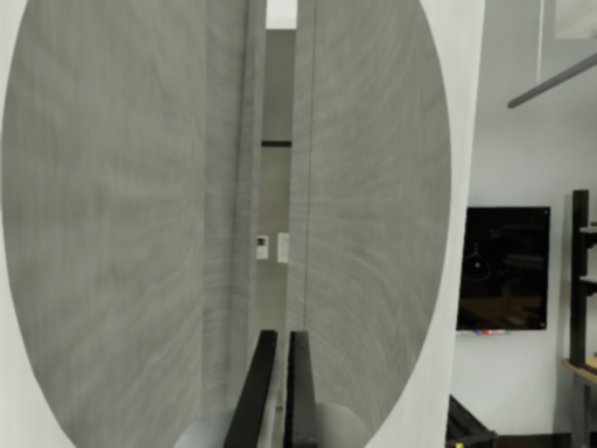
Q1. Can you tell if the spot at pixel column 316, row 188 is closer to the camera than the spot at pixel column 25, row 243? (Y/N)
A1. N

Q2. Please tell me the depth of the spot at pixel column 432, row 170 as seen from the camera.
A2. Roughly 1.5 inches from the viewpoint.

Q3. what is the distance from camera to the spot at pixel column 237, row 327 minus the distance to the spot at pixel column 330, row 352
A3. Around 0.9 inches, I think.

